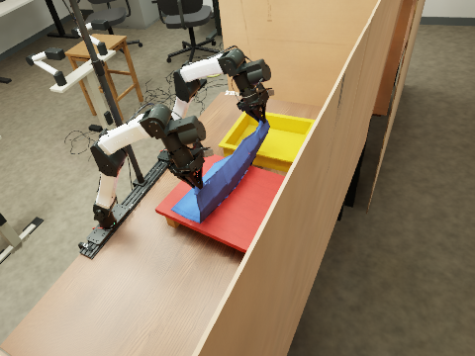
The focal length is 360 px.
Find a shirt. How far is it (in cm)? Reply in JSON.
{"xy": [204, 202], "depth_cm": 115.7}
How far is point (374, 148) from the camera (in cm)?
258.5
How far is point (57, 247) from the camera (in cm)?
241.2
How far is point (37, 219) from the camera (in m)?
2.631
